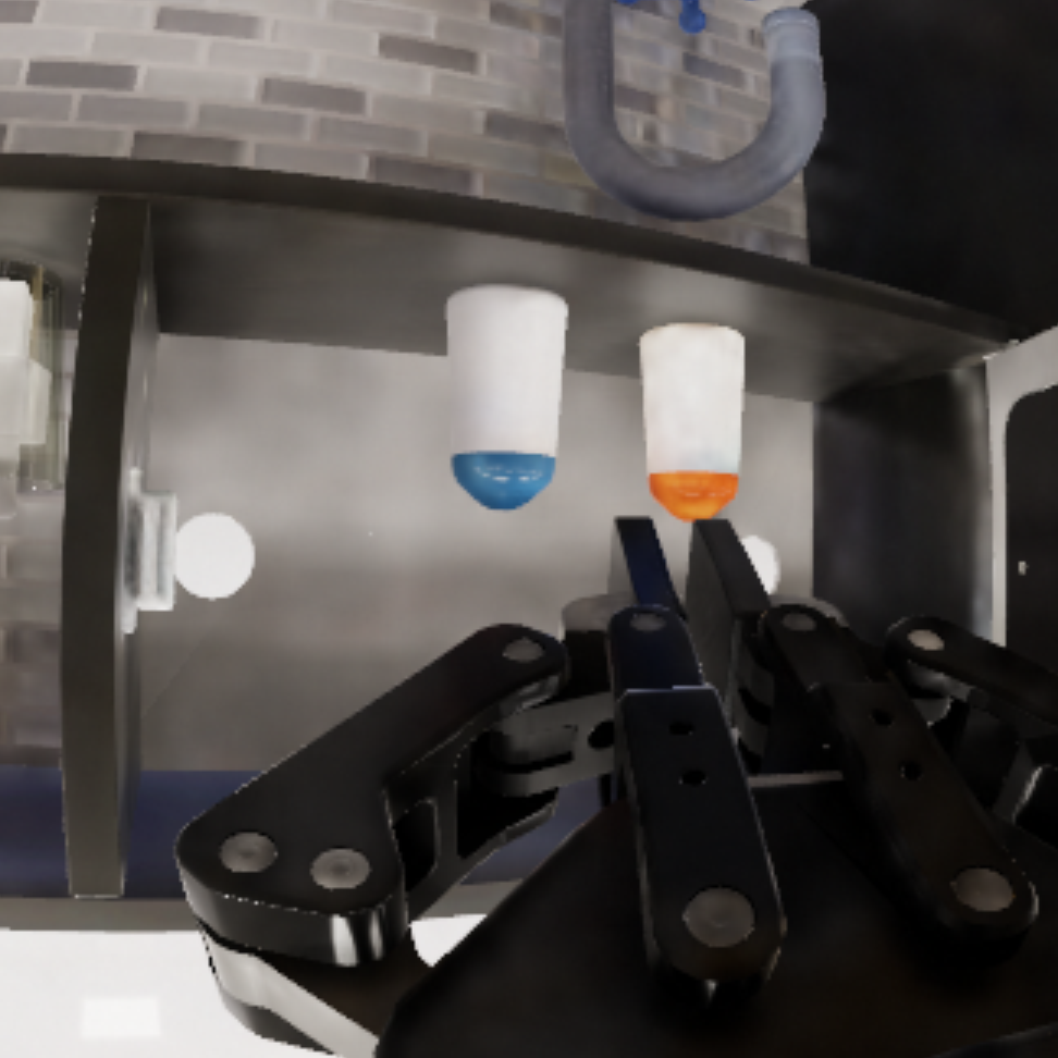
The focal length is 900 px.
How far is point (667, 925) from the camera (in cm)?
6.8
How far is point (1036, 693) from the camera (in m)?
0.104
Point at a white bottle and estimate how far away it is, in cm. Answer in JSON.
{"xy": [697, 367], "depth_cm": 26.9}
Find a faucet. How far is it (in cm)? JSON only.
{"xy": [808, 96], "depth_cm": 25.5}
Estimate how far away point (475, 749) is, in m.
0.124
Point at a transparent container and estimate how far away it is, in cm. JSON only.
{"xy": [14, 354], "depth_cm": 20.4}
